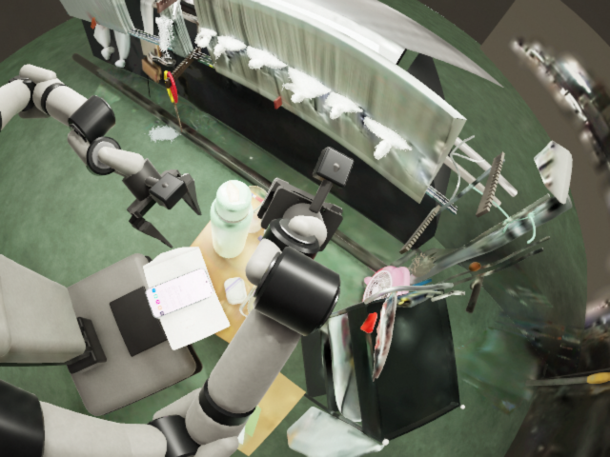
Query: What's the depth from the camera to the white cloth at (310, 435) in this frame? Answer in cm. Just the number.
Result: 66.6
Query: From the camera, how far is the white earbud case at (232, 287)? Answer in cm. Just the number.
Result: 60.9
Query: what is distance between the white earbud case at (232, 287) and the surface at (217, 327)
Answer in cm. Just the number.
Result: 10.2
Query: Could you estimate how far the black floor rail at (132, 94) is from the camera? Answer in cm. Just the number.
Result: 125.7
